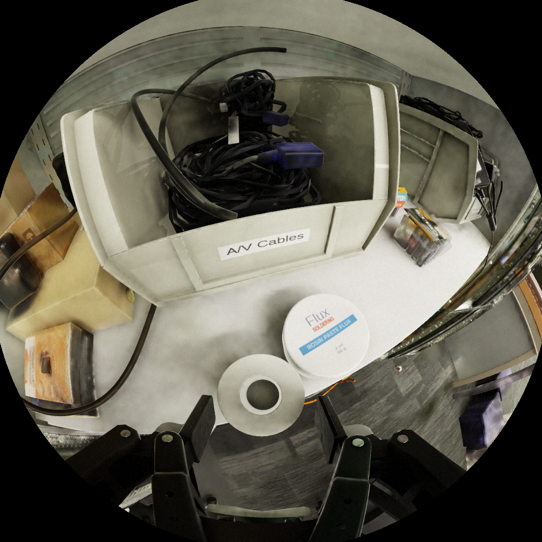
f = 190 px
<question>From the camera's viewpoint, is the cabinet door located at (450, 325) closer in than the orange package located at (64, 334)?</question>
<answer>No</answer>
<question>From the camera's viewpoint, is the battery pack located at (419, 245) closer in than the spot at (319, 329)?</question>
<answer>No</answer>
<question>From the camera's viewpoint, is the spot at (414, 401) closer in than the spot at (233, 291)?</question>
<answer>No</answer>
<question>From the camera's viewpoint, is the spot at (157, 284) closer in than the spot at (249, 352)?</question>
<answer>Yes</answer>
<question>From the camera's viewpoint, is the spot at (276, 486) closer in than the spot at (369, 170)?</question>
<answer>No</answer>
